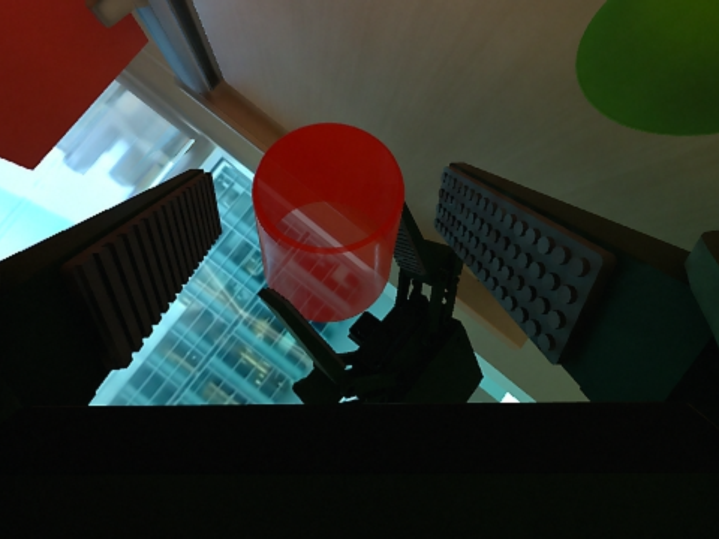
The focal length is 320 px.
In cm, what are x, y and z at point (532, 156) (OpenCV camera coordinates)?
(16.8, -11.4, 34.9)

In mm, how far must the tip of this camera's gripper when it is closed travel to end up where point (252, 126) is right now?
713

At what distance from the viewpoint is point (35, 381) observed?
37 millimetres

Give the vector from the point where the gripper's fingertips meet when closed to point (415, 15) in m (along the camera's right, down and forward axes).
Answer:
(0.058, -0.193, 0.169)

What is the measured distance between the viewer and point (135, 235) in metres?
0.056

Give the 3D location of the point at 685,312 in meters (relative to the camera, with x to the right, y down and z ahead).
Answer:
(0.037, 0.005, 0.043)

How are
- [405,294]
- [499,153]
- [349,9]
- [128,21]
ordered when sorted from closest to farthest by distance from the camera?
[405,294], [349,9], [499,153], [128,21]

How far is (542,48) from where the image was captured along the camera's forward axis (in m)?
0.254

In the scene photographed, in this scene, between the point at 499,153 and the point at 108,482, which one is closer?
the point at 108,482

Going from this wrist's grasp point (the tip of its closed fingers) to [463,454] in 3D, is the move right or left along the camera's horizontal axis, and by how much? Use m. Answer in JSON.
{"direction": "right", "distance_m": 0.020}

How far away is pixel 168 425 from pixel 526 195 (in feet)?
0.259

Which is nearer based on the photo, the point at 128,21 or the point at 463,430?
the point at 463,430

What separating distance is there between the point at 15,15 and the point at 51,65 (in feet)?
0.238

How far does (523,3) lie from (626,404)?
29.7 centimetres

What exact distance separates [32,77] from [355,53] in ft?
1.517

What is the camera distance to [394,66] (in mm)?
350

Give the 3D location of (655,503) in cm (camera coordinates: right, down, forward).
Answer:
(1.6, 1.3, 2.0)

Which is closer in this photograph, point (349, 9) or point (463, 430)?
point (463, 430)

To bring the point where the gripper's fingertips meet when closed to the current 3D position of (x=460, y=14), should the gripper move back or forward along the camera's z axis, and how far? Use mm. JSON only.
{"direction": "forward", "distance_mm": 147}

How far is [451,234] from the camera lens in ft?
0.340

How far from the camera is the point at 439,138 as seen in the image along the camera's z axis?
409 millimetres

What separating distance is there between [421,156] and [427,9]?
7.87 inches

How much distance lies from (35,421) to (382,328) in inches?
8.55

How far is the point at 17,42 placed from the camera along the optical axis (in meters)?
0.353

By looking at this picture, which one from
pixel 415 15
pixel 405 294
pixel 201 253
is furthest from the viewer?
pixel 415 15

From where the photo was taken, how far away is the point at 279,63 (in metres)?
0.479

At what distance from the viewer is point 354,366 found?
0.228m
